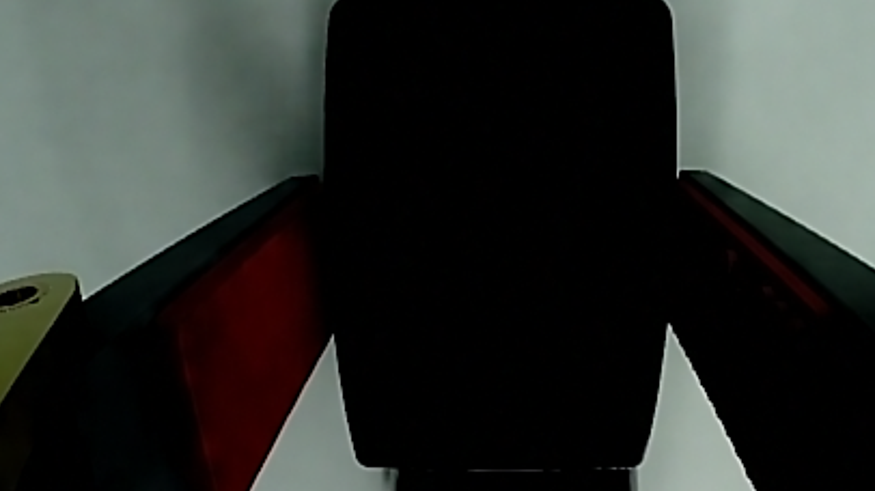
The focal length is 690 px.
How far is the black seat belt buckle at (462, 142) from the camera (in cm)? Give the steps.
Actual size ≈ 4.6 cm
Edges: (323, 142), (676, 142)
Apparent size = 676 − 323 = 353 px
Depth = focal length × actual size / apparent size = 690 × 4.6 / 353 = 9.0 cm
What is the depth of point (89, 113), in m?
0.107
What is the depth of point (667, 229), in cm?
9.0
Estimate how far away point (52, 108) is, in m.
0.106
